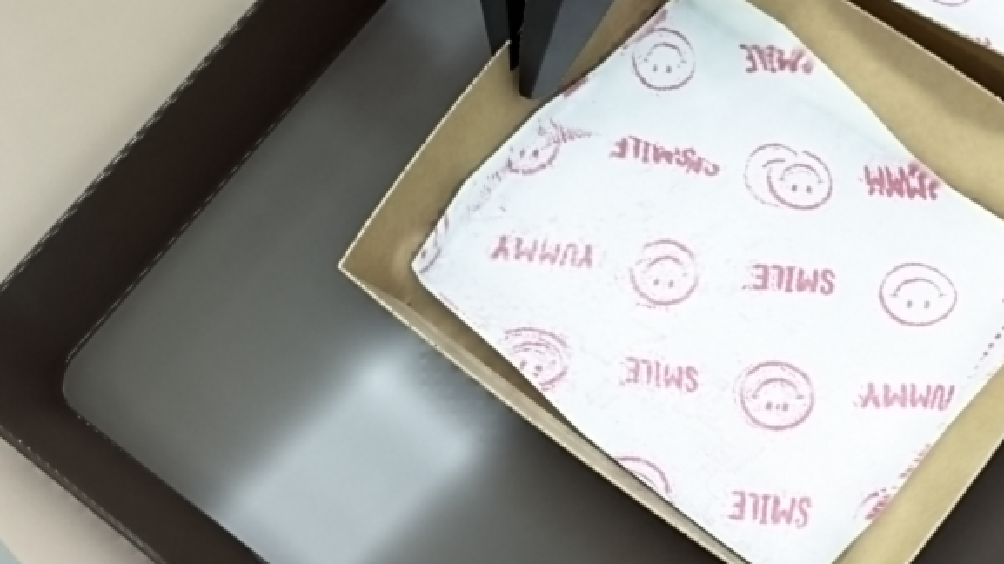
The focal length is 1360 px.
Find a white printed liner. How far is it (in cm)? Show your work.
Position in the image: (759, 303)
Edge pixels: (540, 109), (936, 440)
Size in pixels = √((936 - 540)² + (440 - 109)²) = 516 px
True size ≈ 12.9 cm
Depth = focal length · true size / size in pixels = 1360 · 12.9 / 516 = 34.0 cm
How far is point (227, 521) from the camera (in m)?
0.356
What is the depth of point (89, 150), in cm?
40.3
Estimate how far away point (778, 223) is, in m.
0.354
